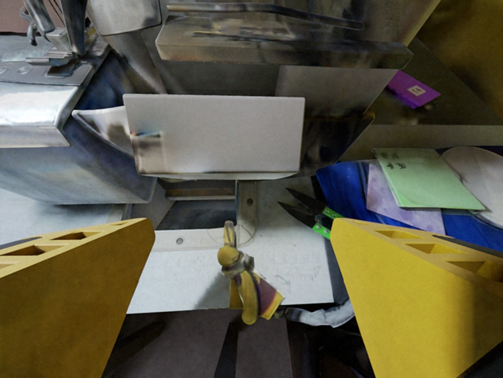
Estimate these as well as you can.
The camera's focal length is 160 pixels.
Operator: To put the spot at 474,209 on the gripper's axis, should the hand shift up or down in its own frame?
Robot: Down.
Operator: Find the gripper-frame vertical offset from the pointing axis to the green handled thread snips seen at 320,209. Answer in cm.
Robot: Down: 2.8 centimetres.
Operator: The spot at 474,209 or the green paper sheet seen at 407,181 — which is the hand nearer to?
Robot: The green paper sheet seen at 407,181.
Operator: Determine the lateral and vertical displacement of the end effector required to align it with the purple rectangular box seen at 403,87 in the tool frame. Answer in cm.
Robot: Right: 22.6 centimetres, up: 8.3 centimetres.
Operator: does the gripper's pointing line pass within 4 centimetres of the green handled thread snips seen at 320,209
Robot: No.
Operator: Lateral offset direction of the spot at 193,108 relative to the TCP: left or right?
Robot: Left.
